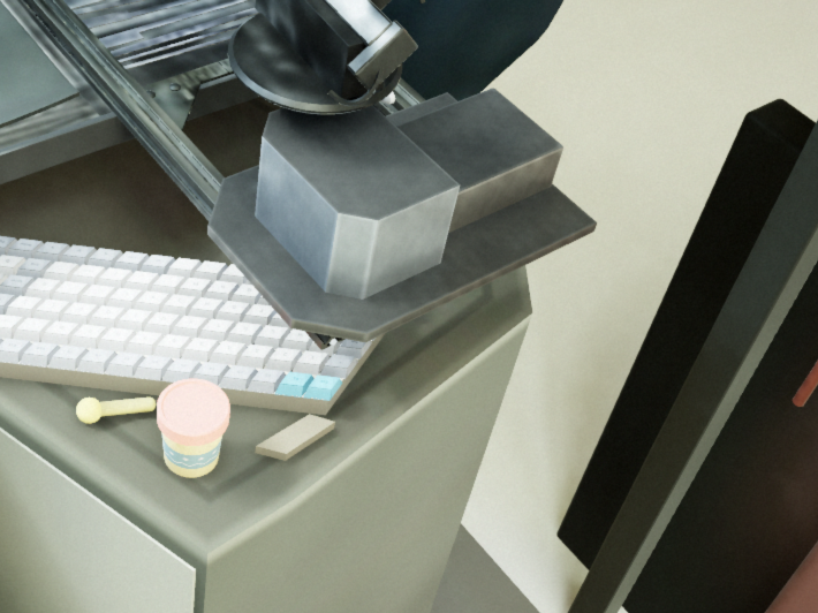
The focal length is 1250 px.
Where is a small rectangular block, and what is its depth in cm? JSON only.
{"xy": [286, 443], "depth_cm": 82.2}
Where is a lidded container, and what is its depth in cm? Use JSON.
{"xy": [197, 436], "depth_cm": 76.5}
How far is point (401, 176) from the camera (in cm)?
72.0
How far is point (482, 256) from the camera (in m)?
0.776
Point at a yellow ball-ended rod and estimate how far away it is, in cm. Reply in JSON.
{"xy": [84, 408], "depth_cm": 81.3}
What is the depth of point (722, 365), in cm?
111.5
